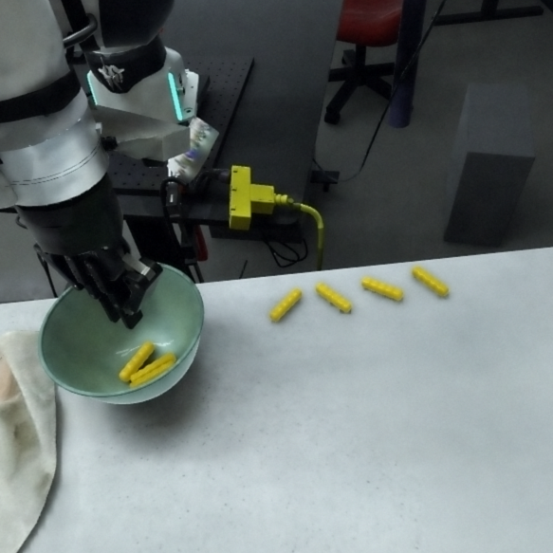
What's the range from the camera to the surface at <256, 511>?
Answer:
445 millimeters
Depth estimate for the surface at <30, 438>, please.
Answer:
490 millimeters
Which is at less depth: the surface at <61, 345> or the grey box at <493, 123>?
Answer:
the surface at <61, 345>
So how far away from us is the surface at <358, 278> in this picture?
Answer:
622 millimeters
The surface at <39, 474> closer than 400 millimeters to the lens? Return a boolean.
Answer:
false
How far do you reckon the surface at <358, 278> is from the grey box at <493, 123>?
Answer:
1275 millimeters
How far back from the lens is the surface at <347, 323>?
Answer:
577 millimeters
